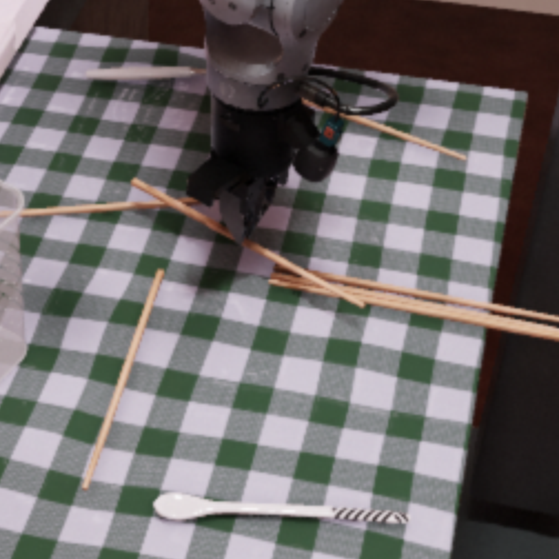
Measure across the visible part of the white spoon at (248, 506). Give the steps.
Physical span ~ 15.0 cm
Endpoints: (153, 505), (363, 509)
Span in the image = sqrt((363 - 153)**2 + (509 - 505)**2) = 210 px
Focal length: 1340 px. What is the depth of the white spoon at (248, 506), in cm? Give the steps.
Distance from the camera = focal length * physical span / span in the image = 1340 * 15.0 / 210 = 95.7 cm
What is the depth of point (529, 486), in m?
1.576
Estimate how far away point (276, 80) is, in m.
0.977
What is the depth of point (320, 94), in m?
0.984
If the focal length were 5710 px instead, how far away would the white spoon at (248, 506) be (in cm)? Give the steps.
Distance from the camera = focal length * physical span / span in the image = 5710 * 15.0 / 210 = 407.9 cm
